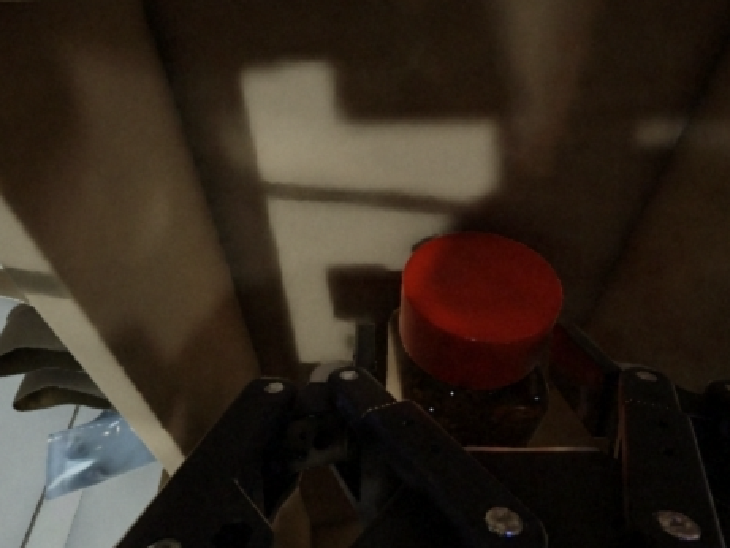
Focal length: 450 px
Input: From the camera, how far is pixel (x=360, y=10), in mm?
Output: Approx. 121 mm.
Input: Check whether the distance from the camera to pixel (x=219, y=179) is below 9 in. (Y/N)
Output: Y.
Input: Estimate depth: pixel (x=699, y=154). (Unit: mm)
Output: Approx. 150 mm.
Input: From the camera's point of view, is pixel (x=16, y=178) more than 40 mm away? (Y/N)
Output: Y.
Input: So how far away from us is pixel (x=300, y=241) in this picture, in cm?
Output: Approx. 17.5 cm.
